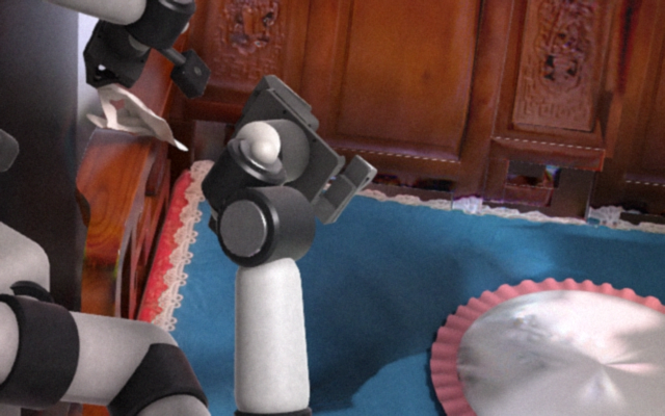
From this vantage point, how far off is the white cloth @ (128, 118)? Give it in metres. Roughly is fine.
2.0 metres.
From this vantage point, how far off is the spot at pixel (185, 115)? Give it in metres. Roughly is fine.
2.4 metres.
From this vantage point, how far off is the spot at pixel (367, 179)? Give it in metres. Roughly is fine.
1.5 metres.
From this vantage point, how far off is the spot at pixel (519, 280)? Give it in metres. Roughly is fine.
2.3 metres.
From this vantage point, how far off is the spot at pixel (475, 302)? Give it in metres. Roughly is fine.
2.2 metres.
From this vantage point, how far off is the spot at pixel (470, 365)? Give it in metres. Roughly is fine.
2.1 metres.
